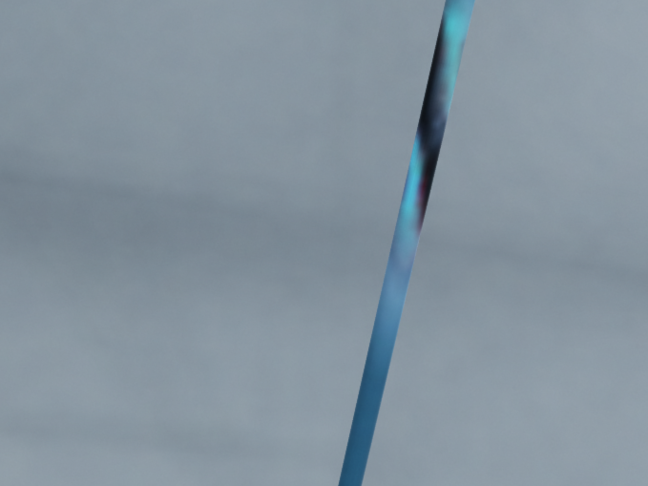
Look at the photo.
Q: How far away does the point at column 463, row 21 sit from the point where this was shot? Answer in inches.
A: 19.1 inches
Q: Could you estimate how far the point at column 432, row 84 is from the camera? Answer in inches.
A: 19.7 inches
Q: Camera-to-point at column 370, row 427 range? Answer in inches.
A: 23.3 inches
